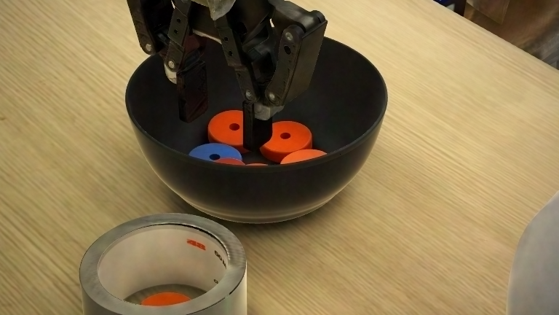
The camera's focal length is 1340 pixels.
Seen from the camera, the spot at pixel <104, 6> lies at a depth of 110.6 cm.
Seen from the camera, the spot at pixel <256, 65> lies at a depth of 80.2 cm.
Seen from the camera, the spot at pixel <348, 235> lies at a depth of 85.8 cm.
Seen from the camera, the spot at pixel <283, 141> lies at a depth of 91.9 cm.
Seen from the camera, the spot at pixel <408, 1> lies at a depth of 111.3 cm.
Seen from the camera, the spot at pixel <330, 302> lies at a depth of 80.6 cm.
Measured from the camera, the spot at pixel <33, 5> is 110.7 cm away.
